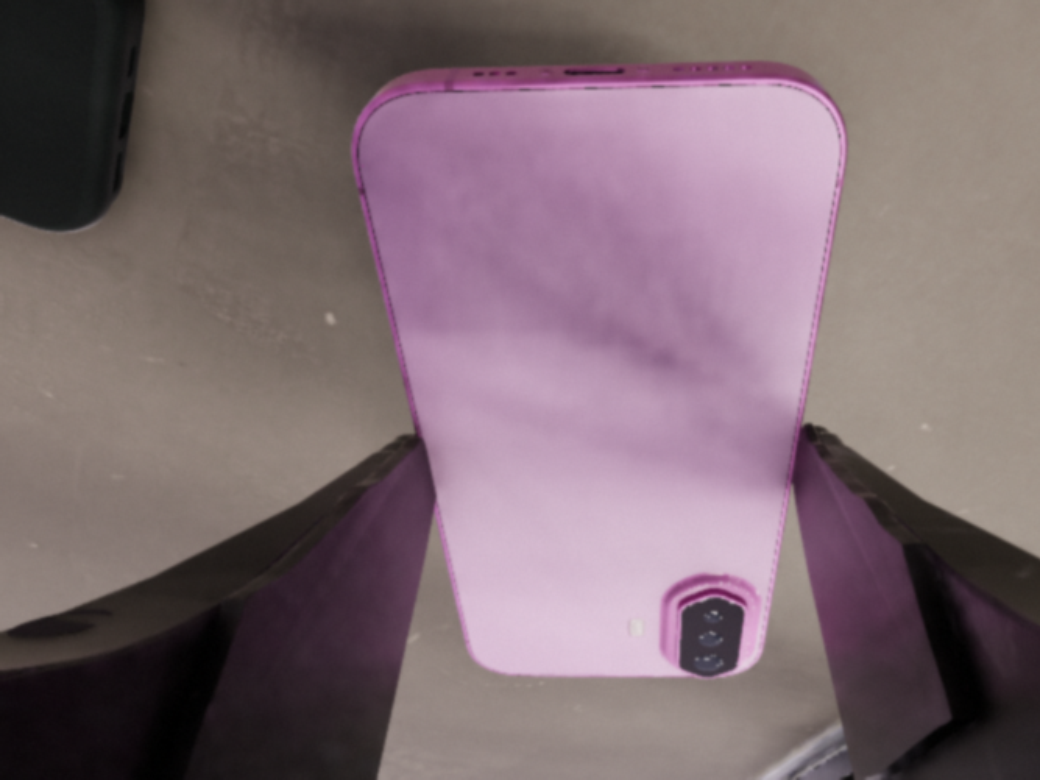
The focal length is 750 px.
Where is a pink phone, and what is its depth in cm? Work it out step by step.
Location: (677, 353)
Endpoints: (402, 377), (812, 367)
Apparent span = √((812 − 402)² + (377 − 367)²) = 410 px
Physical span ≈ 7.1 cm
Distance from the camera = focal length × physical span ÷ apparent span = 750 × 7.1 ÷ 410 = 13.0 cm
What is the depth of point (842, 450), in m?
0.126
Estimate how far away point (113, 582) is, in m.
0.307
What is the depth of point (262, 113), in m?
0.172
